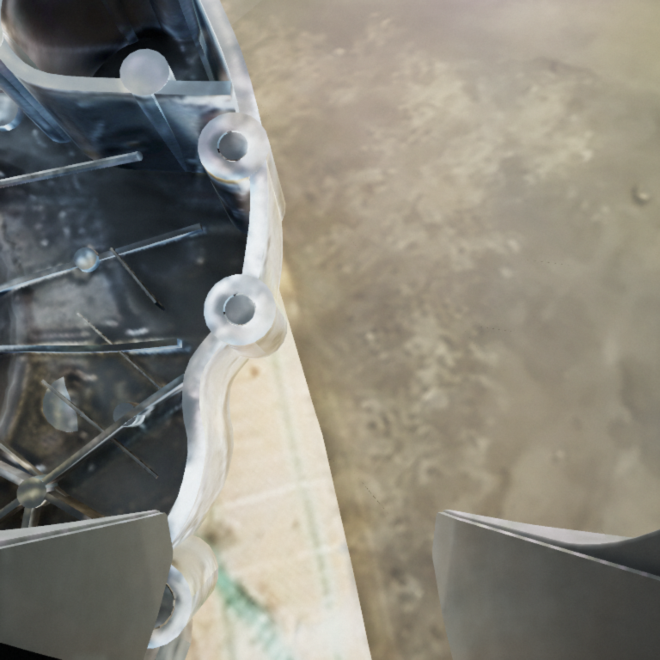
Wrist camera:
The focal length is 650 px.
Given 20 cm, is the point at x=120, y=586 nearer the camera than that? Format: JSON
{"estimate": true}
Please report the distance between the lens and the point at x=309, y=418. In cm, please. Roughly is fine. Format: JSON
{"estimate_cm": 29}
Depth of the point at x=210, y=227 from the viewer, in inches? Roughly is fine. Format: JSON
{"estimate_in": 10}
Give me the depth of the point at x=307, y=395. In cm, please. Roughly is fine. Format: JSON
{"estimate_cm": 30}
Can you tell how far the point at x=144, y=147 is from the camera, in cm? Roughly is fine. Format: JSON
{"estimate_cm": 25}
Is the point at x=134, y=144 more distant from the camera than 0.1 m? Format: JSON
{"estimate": true}
